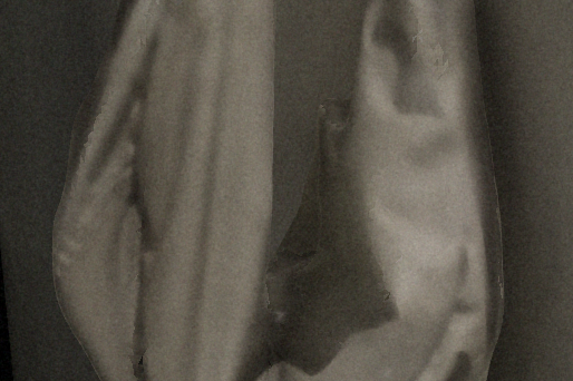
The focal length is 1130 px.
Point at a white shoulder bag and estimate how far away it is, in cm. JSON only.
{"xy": [319, 358], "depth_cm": 52.2}
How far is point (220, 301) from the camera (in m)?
0.528
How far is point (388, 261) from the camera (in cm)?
51.9
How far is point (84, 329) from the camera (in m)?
0.509
